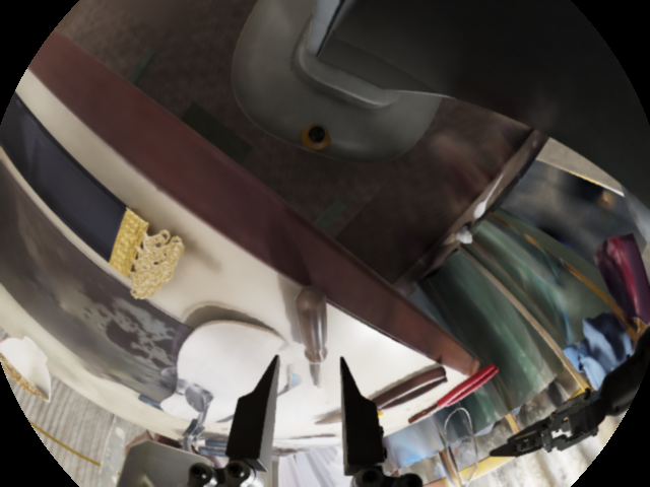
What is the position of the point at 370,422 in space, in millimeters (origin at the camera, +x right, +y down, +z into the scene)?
(17, 66, 69)

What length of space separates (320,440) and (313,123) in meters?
0.617

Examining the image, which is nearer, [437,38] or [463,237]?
[437,38]

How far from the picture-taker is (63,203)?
2.85 inches

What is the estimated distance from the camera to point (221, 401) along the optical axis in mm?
183

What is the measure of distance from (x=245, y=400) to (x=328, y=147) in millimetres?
549

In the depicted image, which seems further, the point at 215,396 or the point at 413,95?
the point at 413,95

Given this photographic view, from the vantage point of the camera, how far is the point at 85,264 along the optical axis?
9.7 centimetres

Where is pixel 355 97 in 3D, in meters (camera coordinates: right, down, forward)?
(0.063, -0.296, 0.420)

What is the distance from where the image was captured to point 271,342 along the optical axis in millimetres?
143

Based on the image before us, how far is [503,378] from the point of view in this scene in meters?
0.304

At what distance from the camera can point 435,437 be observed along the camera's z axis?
1.021 feet

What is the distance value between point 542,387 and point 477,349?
0.549 feet

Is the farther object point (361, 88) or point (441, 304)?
point (441, 304)

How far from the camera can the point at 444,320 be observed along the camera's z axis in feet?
1.576

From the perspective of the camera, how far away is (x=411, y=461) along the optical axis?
30.3 cm

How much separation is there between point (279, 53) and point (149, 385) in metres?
0.616
